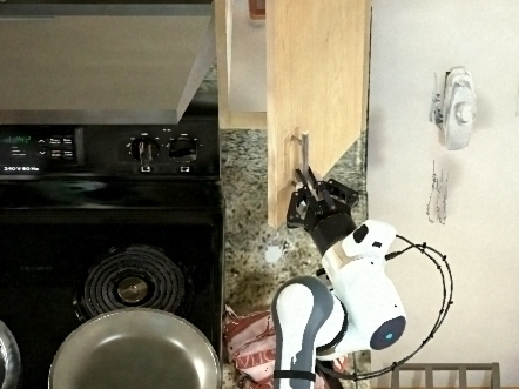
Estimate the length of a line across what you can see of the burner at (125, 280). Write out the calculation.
Actual span ≈ 18.2 cm
Endpoints: (85, 282), (181, 279)
Span in the image = √((181 - 85)² + (282 - 279)²) = 96 px
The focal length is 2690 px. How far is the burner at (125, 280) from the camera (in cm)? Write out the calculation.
Distance = focal length · actual span / span in the image = 2690 · 18.2 / 96 = 510.0 cm
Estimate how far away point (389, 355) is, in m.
5.855
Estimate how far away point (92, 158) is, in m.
5.074
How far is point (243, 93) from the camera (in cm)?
468.8
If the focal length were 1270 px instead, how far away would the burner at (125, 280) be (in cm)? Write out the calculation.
Distance = focal length · actual span / span in the image = 1270 · 18.2 / 96 = 240.8 cm
